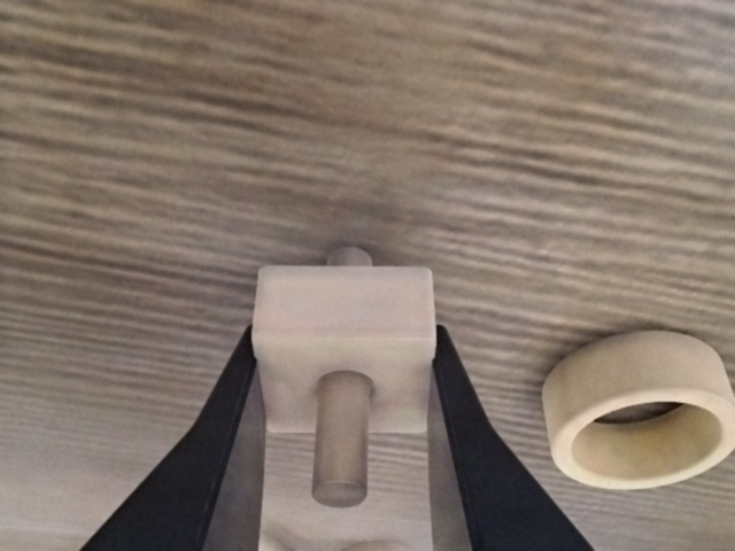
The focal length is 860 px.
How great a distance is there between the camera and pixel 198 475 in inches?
4.58

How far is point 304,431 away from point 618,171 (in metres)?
0.07

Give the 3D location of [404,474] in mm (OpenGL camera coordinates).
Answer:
(10, -53, -227)

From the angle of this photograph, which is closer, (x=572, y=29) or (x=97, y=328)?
(x=572, y=29)

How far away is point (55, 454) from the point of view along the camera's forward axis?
0.22 m

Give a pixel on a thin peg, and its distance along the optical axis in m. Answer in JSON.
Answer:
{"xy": [339, 441], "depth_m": 0.135}

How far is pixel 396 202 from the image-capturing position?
155mm

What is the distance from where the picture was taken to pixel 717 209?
6.16 inches

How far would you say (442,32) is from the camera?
0.13 metres

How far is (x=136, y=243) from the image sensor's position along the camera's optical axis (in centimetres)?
16.3

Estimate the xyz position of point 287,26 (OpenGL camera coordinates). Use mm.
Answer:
(-12, 37, -129)

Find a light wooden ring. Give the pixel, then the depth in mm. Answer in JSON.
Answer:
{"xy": [574, 402], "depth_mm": 180}

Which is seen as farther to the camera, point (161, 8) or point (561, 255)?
point (561, 255)

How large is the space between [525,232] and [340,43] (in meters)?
0.05

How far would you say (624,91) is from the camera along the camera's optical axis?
0.14 m

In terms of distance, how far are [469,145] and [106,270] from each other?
0.247 ft

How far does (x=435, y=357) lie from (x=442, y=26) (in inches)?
2.06

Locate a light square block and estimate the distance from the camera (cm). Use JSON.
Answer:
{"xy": [320, 325], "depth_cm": 13.8}

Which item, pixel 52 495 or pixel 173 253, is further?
pixel 52 495

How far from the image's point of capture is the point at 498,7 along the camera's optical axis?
12.7 centimetres
